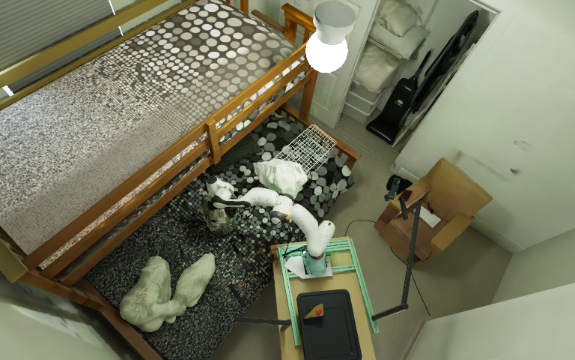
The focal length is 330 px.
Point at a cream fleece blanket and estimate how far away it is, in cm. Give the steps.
Pixel: (137, 308)
Edge pixels: (142, 269), (195, 304)
Size in the image = √((195 − 142)² + (304 − 269)²) = 64 px
Actual size ≈ 41.5 cm
Depth = focal length × actual size / size in the image = 330 × 41.5 / 64 = 214.0 cm
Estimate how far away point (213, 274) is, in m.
2.331
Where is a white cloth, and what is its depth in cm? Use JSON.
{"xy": [289, 172], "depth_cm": 230.6}
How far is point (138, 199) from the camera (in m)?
1.639
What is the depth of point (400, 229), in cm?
302.4
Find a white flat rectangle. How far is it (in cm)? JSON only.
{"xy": [424, 215], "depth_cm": 309.5}
